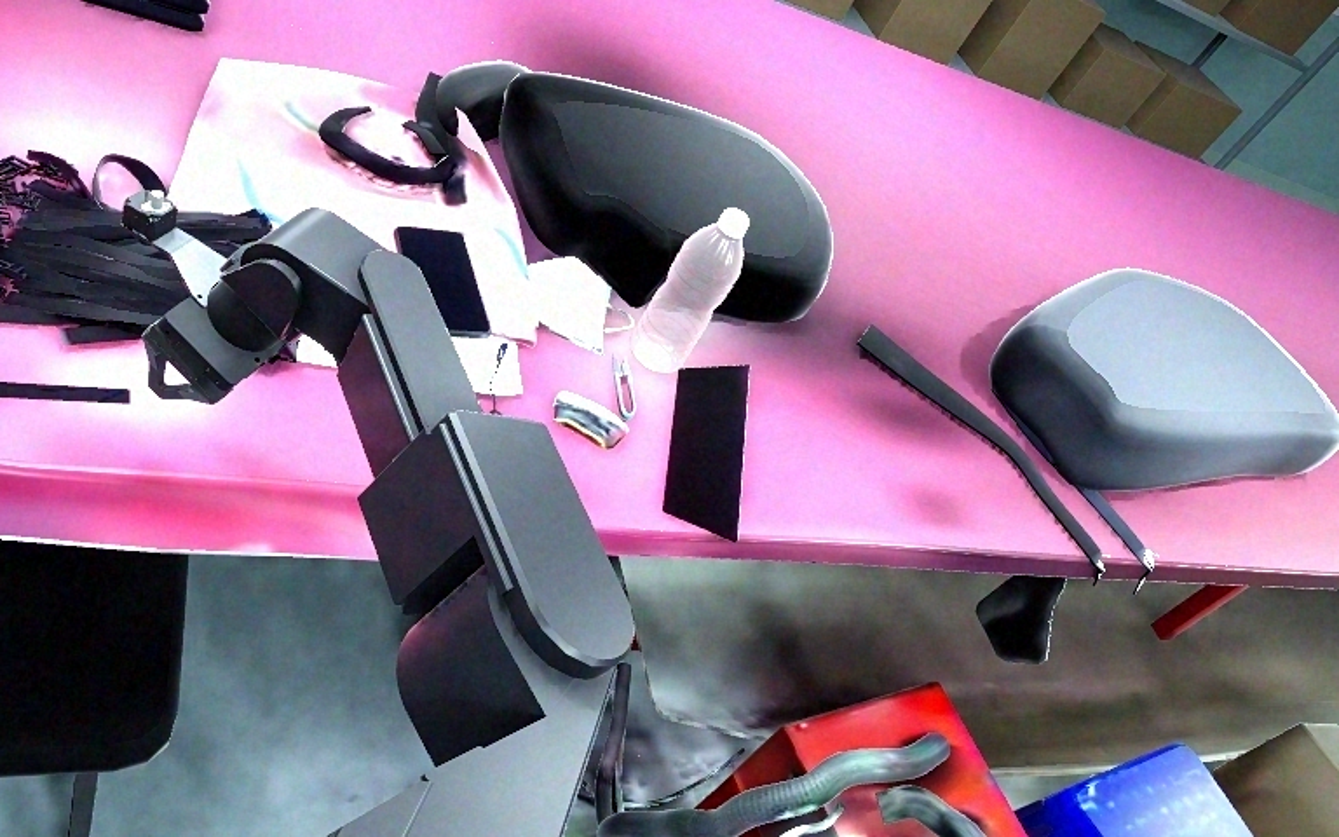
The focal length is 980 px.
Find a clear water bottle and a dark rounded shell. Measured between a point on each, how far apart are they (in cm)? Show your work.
Clear water bottle: at (693, 278), depth: about 105.6 cm
Dark rounded shell: at (1128, 403), depth: about 137.3 cm
Difference across the image: about 63.0 cm
Depth difference = 137.3 - 105.6 = 31.7 cm
Straight-line distance = sqrt(difference across the image^2 + depth difference^2) = sqrt(63.0^2 + 31.7^2) = 70.5 cm
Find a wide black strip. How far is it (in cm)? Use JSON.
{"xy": [717, 455], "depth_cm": 109.3}
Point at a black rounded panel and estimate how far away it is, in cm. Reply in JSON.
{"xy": [626, 173], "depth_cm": 126.9}
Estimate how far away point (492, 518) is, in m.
0.526
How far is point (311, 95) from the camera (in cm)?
120.1
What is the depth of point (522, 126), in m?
1.263
